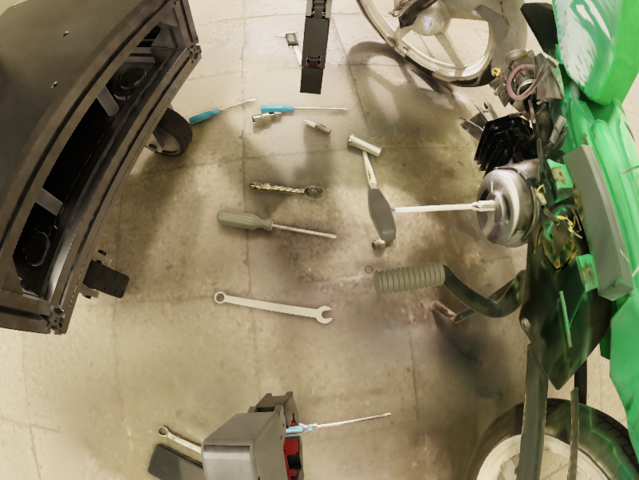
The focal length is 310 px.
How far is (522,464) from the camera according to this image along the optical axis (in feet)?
0.908

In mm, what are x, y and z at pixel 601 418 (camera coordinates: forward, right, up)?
(227, 349, -216)

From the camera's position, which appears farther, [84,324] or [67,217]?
[84,324]

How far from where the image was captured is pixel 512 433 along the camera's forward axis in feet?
1.217

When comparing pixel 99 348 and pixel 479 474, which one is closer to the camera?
pixel 479 474

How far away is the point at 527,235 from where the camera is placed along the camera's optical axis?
0.336 metres

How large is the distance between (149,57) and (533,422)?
32.30 inches

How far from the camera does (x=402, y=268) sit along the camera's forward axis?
1.401ft

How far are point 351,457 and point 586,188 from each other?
562 mm

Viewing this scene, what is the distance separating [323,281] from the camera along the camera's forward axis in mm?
594

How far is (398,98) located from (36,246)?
0.852m

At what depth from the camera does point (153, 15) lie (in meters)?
0.304

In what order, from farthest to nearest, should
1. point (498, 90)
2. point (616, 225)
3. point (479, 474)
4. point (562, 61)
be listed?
1. point (479, 474)
2. point (498, 90)
3. point (562, 61)
4. point (616, 225)

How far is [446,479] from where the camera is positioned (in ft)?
1.579

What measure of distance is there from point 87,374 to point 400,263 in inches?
27.41

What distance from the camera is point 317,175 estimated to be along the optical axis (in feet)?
2.179

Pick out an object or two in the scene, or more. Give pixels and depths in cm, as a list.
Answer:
- round metal engine component [503,182]: 35.3 cm
- silver ratchet handle [314,194]: 62.3 cm
- grey handled screwdriver [248,222]: 58.9 cm
- black phone [193,477]: 43.9 cm

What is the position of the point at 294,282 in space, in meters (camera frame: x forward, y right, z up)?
(0.588, -0.047, -0.080)
